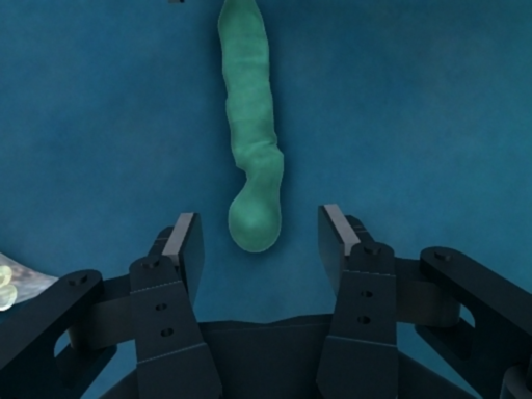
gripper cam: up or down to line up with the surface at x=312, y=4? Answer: up
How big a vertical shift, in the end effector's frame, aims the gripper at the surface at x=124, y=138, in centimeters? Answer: up 2.7
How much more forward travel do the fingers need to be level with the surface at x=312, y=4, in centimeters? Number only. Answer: 9.3
